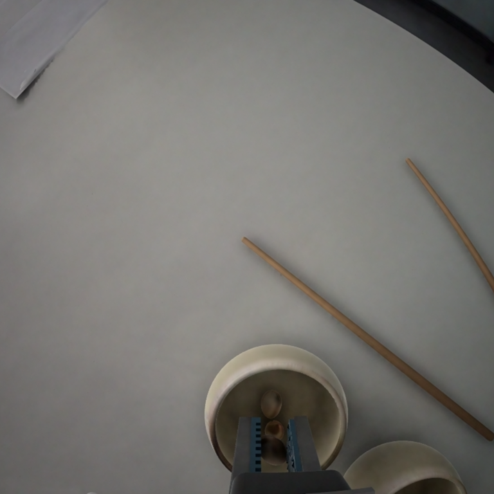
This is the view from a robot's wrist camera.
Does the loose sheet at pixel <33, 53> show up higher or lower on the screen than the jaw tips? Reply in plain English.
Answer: The loose sheet at pixel <33, 53> is higher in the image.
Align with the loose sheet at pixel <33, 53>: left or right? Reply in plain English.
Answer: Left, no doubt.
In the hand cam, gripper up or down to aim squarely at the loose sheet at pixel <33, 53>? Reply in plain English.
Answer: It's up.
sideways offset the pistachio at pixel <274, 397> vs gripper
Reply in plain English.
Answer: Roughly 0.1 inches right for the pistachio at pixel <274, 397>.
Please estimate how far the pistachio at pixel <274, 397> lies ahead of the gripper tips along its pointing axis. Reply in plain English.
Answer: I'd say 1.9 inches.
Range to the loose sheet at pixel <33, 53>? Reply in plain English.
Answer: Estimated at 10.7 inches.
